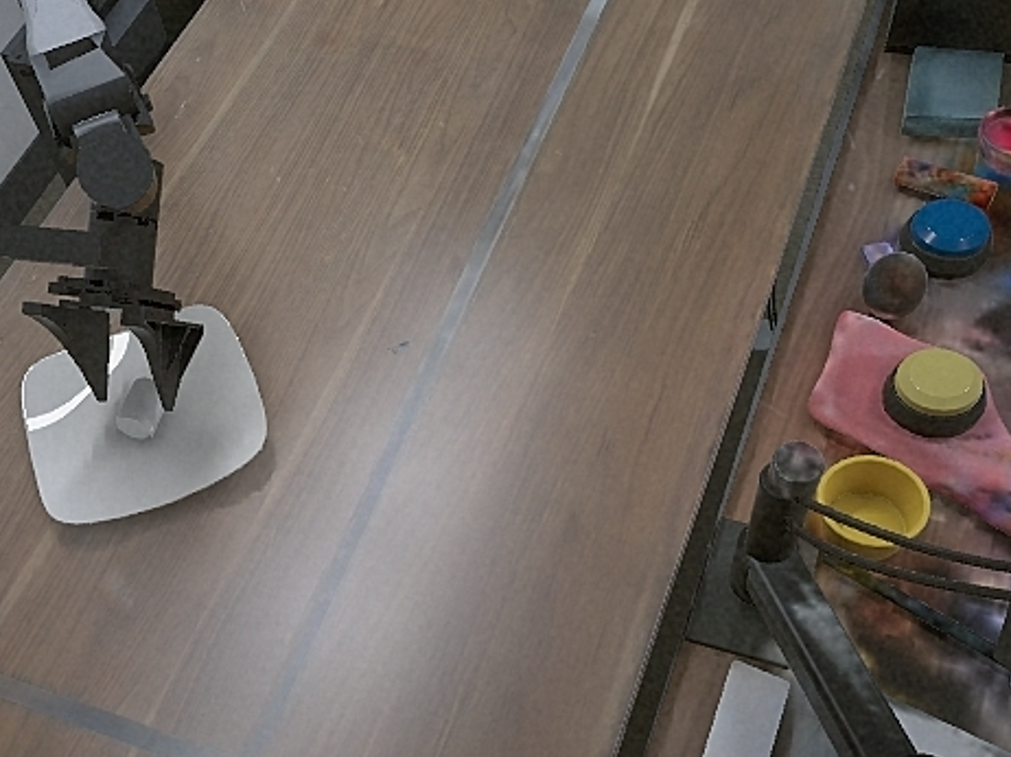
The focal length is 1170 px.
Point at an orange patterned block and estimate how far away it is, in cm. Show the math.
Position in the image: (950, 189)
Edge pixels: (897, 168), (993, 197)
Span in pixels = sqrt((993 - 897)^2 + (197 - 168)^2) = 100 px
Physical span: about 9.2 cm
Depth = focal length * physical span / span in pixels = 1170 * 9.2 / 100 = 107.6 cm
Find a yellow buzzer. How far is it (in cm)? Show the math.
Position in the image: (942, 399)
Edge pixels: (934, 347), (934, 437)
Span in pixels = 437 - 347 = 90 px
Physical span: about 7.8 cm
Depth = focal length * physical span / span in pixels = 1170 * 7.8 / 90 = 101.4 cm
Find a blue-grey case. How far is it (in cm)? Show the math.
Position in the image: (939, 99)
Edge pixels: (906, 90), (999, 97)
Span in pixels = sqrt((999 - 906)^2 + (97 - 90)^2) = 93 px
Physical span: about 8.9 cm
Depth = focal length * physical span / span in pixels = 1170 * 8.9 / 93 = 112.0 cm
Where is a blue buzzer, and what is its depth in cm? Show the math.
Position in the image: (942, 226)
Edge pixels: (918, 210), (982, 268)
Span in pixels = sqrt((982 - 918)^2 + (268 - 210)^2) = 86 px
Physical span: about 8.0 cm
Depth = focal length * physical span / span in pixels = 1170 * 8.0 / 86 = 108.8 cm
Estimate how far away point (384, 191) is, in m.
1.192
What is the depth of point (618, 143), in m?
1.181
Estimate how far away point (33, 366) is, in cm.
109.8
